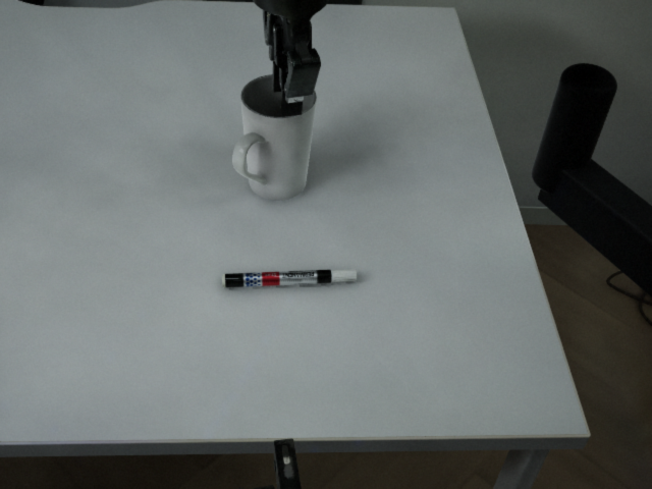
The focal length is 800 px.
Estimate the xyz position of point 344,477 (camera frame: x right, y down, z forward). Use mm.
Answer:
(36, 440, 1504)

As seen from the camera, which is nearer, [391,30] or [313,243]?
[313,243]

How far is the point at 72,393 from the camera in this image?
29.59 inches

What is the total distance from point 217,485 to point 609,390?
0.836 m

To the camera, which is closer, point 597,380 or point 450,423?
point 450,423

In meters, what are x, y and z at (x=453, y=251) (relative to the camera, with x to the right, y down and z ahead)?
(0.146, 0.008, 0.912)

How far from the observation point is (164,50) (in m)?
1.170

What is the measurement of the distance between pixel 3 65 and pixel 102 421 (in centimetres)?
62.0

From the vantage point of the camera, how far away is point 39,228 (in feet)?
2.956

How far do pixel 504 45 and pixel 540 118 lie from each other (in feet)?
0.721

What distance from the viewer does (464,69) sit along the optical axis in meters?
1.177

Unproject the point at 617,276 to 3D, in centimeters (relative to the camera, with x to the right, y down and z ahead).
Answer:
(70.3, 7.7, 191.9)

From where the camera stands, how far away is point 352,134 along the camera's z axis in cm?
105.3

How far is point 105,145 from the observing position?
101.1cm

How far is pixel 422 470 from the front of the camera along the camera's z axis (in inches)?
59.98

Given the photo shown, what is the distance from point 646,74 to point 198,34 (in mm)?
1032

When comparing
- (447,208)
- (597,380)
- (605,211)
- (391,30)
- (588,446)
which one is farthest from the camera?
(597,380)

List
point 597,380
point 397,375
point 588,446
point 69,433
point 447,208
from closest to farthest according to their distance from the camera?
point 69,433, point 397,375, point 447,208, point 588,446, point 597,380

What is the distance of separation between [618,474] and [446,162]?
86.0 cm

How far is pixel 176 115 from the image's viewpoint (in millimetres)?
1062

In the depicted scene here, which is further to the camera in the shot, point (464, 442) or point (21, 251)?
point (21, 251)

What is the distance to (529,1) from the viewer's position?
1600 millimetres

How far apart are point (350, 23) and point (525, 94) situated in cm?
64.6
